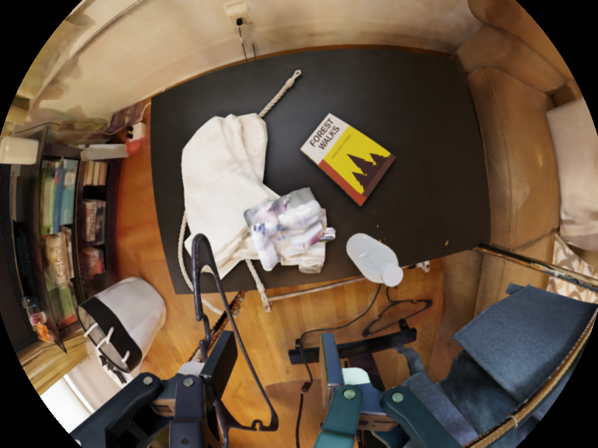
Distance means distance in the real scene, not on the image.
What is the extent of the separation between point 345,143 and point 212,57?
2.854 ft

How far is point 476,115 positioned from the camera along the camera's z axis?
520 mm

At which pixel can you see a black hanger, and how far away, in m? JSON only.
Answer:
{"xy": [202, 245], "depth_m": 0.252}

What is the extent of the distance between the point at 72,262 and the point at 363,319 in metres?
1.572

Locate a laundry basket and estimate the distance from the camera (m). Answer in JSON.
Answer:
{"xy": [122, 328], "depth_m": 0.640}

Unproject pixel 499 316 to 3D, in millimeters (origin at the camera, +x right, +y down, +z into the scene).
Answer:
(323, 149, 215)

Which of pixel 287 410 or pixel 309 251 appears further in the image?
pixel 287 410

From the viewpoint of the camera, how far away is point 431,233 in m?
0.448

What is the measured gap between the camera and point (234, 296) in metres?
0.586

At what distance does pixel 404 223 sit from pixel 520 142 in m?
0.554

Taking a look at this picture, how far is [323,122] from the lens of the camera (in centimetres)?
41.5

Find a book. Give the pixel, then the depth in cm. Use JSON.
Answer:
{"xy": [330, 143], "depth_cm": 42.0}

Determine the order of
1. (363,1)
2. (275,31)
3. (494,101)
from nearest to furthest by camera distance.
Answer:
(494,101), (363,1), (275,31)

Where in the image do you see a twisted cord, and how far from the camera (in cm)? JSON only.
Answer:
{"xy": [181, 240], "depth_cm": 45.8}

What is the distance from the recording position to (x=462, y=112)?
41.0cm

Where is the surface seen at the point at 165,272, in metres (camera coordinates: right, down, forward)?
(-0.703, 0.257, 0.962)

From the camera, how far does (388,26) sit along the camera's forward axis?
63.9 cm

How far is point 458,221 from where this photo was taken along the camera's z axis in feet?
1.452

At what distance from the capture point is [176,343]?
39.89 inches

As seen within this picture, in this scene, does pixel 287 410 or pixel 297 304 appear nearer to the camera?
pixel 297 304

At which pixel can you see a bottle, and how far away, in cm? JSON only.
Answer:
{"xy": [379, 268], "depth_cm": 27.9}

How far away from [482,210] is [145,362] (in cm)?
203.2
